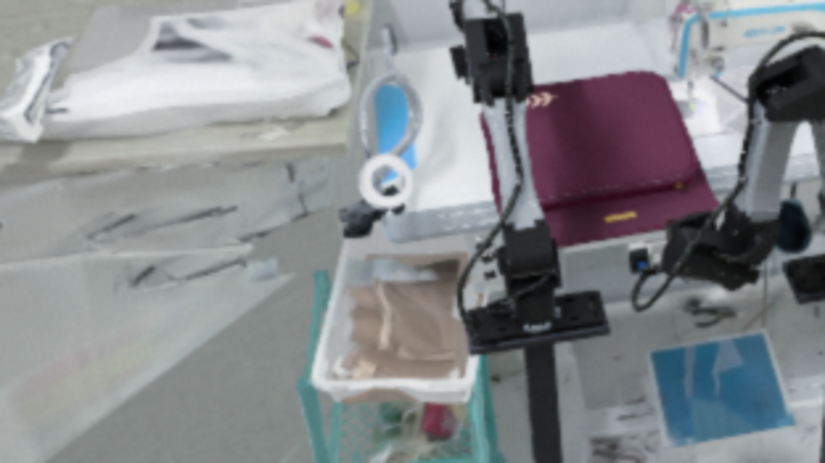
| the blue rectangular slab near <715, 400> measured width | 0.3m |
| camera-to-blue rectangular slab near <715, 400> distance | 2.7m |
